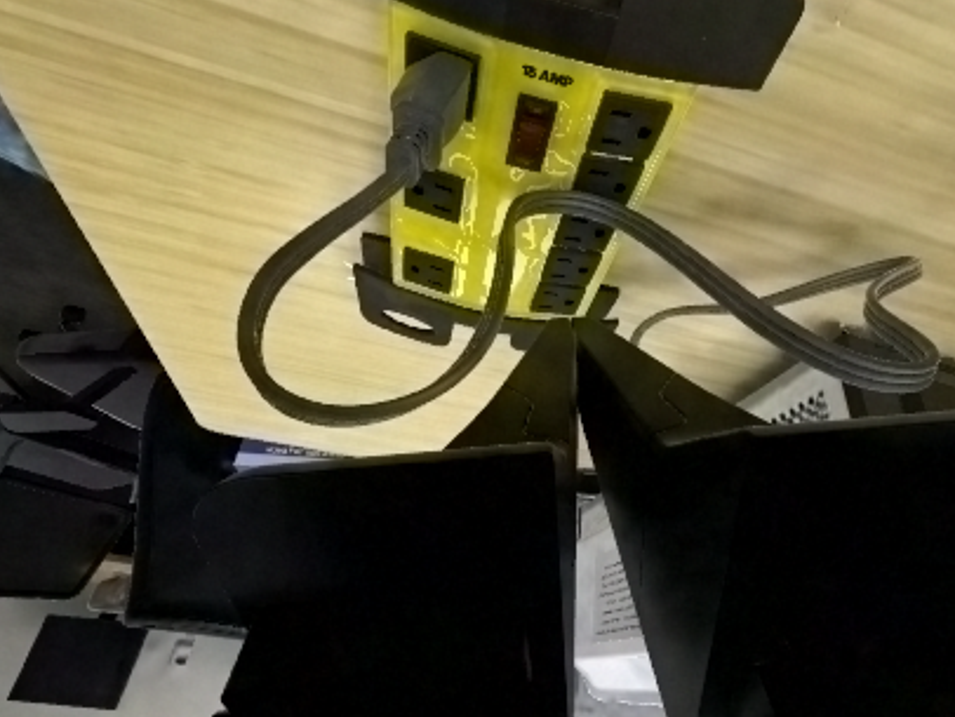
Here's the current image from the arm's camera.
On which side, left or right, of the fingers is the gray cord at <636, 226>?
Right
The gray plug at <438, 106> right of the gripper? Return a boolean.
False
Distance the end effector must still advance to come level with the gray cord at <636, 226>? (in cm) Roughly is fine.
12 centimeters
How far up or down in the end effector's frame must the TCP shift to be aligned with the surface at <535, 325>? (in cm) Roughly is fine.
Down 10 centimeters
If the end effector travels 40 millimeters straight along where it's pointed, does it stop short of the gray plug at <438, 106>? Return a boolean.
True
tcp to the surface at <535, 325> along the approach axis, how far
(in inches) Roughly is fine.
7 inches
